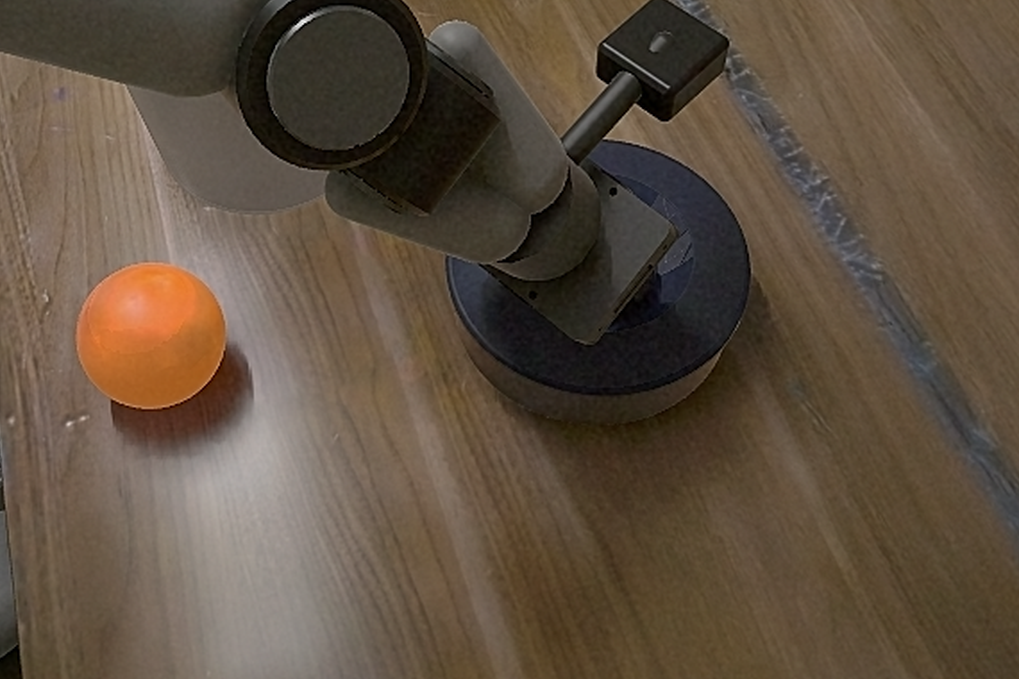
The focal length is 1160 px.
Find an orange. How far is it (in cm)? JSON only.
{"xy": [158, 352], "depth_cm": 57.3}
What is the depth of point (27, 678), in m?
0.554
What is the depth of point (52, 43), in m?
0.338
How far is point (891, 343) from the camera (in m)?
0.620
